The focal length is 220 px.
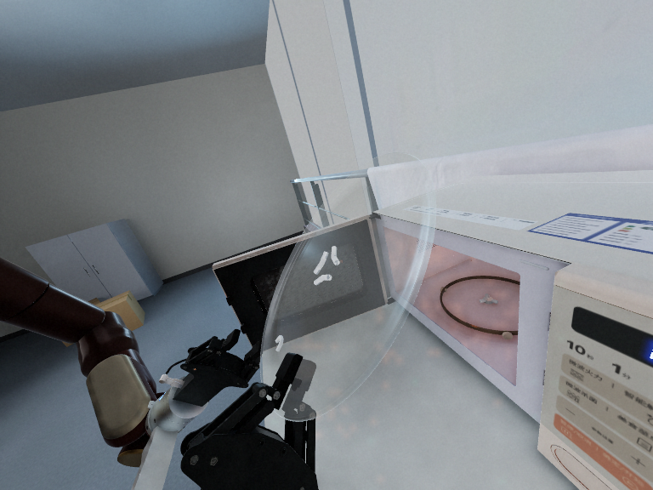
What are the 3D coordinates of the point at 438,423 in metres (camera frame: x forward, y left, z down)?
(0.322, -0.165, 0.262)

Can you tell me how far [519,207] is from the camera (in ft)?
1.019

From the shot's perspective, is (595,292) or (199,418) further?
(199,418)

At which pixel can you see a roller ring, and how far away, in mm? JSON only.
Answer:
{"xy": [508, 334], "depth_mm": 366}

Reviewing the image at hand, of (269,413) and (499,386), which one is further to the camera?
(499,386)

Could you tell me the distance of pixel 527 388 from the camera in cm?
27.8

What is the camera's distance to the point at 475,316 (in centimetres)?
42.7

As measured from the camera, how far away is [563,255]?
0.640 feet

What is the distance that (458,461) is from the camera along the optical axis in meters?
0.280

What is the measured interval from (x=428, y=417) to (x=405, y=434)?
0.143 feet

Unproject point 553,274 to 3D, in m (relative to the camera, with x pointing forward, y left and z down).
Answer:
(0.206, -0.213, 0.028)

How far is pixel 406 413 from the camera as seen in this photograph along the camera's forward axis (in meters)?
0.345

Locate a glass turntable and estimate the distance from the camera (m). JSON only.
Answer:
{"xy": [387, 199], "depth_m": 0.177}

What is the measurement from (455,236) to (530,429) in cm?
27.2

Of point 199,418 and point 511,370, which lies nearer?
point 511,370

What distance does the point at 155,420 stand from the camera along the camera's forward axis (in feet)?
1.035

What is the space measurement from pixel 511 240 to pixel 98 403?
0.617 m

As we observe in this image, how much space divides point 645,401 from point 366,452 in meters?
0.298

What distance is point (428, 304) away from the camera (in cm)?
49.1
